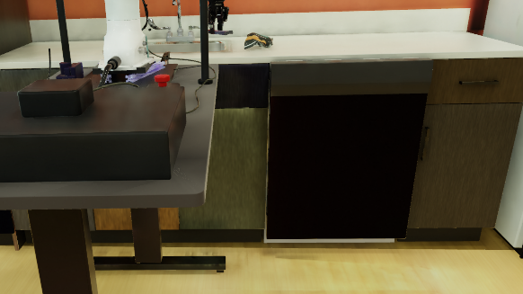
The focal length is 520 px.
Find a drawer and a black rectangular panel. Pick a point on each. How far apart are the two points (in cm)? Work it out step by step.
Drawer: at (453, 72), depth ≈ 199.1 cm
Black rectangular panel: at (326, 120), depth ≈ 203.3 cm
Offset in the image plane ≈ 51.1 cm
Depth offset = 203.3 − 199.1 = 4.2 cm
Distance = √(offset in the image plane² + depth offset²) = √(51.1² + 4.2²) = 51.3 cm
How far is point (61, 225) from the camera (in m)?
0.979
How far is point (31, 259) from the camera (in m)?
2.347
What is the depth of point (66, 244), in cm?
99.5
